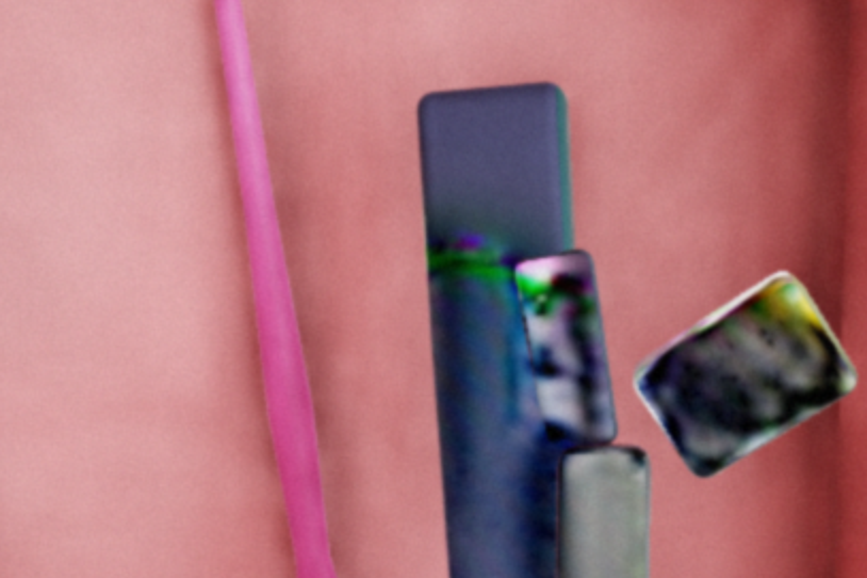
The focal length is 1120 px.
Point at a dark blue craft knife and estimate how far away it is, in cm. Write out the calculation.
Position in the image: (495, 278)
Opposite edges: (447, 577), (649, 562)
Apparent span = √((649 − 447)² + (577 − 562)²) = 203 px
Actual span ≈ 1.9 cm
Depth = focal length × actual span ÷ apparent span = 1120 × 1.9 ÷ 203 = 10.5 cm
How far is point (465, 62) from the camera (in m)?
0.14
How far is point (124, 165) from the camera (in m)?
0.13
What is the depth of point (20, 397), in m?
0.14
